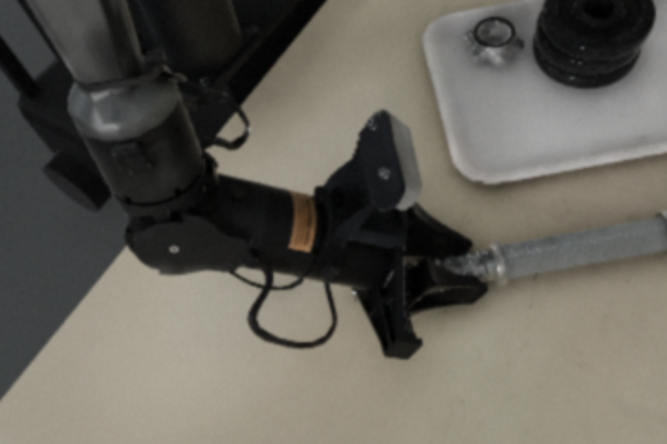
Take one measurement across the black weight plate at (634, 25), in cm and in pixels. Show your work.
Actual span ≈ 9.4 cm
Edges: (541, 15), (655, 15)
Span in the image = 655 − 541 = 114 px
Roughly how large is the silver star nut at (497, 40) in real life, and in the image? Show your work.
Actual span ≈ 4.4 cm
Edges: (469, 51), (516, 33)
Span in the image = √((516 − 469)² + (51 − 33)²) = 50 px
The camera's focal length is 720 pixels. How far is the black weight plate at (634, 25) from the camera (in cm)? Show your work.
Distance = focal length × actual span / span in the image = 720 × 9.4 / 114 = 59.4 cm
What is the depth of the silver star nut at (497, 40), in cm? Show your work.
Distance = focal length × actual span / span in the image = 720 × 4.4 / 50 = 63.4 cm
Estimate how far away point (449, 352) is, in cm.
54.1
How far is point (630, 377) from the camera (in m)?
0.517
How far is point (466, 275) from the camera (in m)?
0.542
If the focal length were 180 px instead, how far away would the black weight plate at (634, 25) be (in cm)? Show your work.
Distance = focal length × actual span / span in the image = 180 × 9.4 / 114 = 14.8 cm
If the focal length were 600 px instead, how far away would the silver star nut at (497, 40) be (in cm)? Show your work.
Distance = focal length × actual span / span in the image = 600 × 4.4 / 50 = 52.8 cm
